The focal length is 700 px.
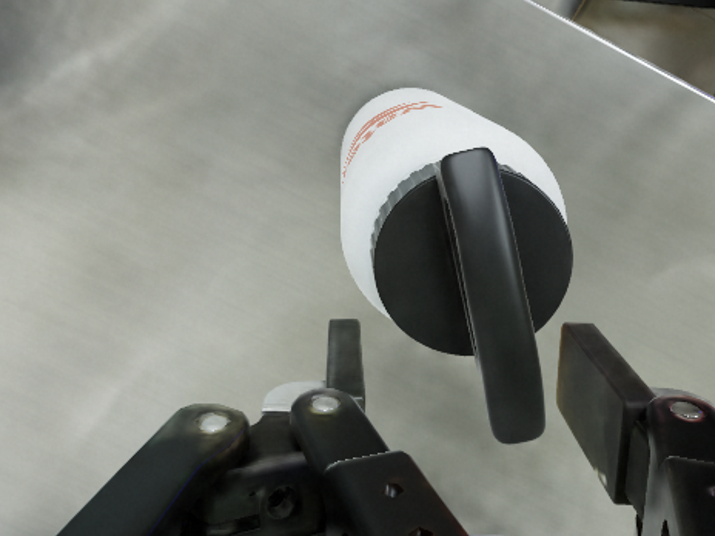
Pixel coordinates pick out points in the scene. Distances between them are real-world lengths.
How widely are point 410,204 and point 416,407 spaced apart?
0.318 m

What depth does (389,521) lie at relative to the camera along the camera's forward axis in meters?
0.090

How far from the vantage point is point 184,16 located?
435 mm

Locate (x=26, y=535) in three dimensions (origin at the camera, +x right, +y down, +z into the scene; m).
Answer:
(-0.257, 0.203, 0.555)

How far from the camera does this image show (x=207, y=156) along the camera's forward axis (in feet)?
1.525

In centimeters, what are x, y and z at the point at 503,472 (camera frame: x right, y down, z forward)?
(10.5, 14.7, 54.5)

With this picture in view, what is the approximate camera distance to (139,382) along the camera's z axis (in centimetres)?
51.6

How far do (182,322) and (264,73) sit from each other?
187 millimetres

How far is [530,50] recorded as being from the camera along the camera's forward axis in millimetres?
448

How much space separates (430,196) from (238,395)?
1.084ft

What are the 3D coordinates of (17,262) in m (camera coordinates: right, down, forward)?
(-0.242, -0.005, 0.486)

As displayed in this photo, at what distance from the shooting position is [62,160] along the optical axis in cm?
46.3

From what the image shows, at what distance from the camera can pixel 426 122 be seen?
0.271m

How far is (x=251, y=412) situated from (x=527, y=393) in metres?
0.347

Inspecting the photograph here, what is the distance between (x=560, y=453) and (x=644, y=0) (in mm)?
913

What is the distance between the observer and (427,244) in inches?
9.36

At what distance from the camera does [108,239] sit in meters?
0.482

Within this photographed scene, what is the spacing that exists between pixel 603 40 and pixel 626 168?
8.7cm
